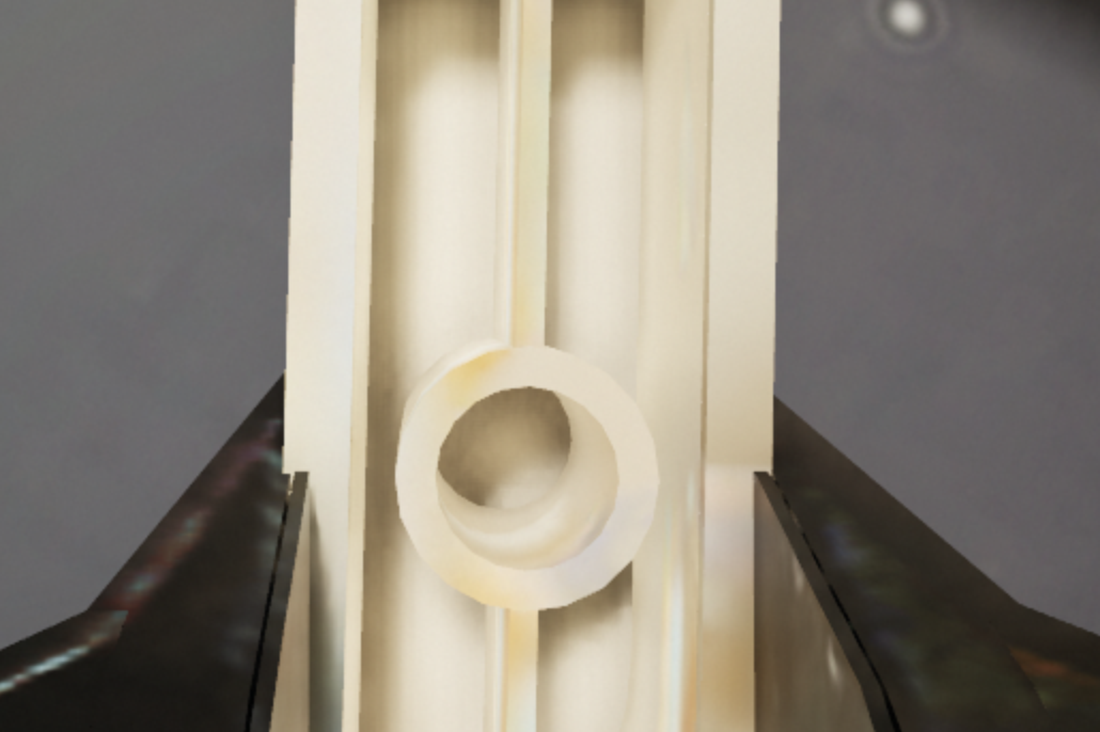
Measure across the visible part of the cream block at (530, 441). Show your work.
True size ≈ 2.1 cm
Endpoints: (284, 437), (772, 445)
Size in the image = √((772 - 284)² + (445 - 437)²) = 488 px
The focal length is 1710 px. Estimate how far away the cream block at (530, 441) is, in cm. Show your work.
Distance = focal length · true size / size in the image = 1710 · 2.1 / 488 = 7.4 cm
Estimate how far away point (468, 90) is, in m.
0.095
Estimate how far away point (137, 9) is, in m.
0.179
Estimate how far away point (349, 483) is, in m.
0.072
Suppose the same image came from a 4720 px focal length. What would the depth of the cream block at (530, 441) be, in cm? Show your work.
Distance = focal length · true size / size in the image = 4720 · 2.1 / 488 = 20.3 cm
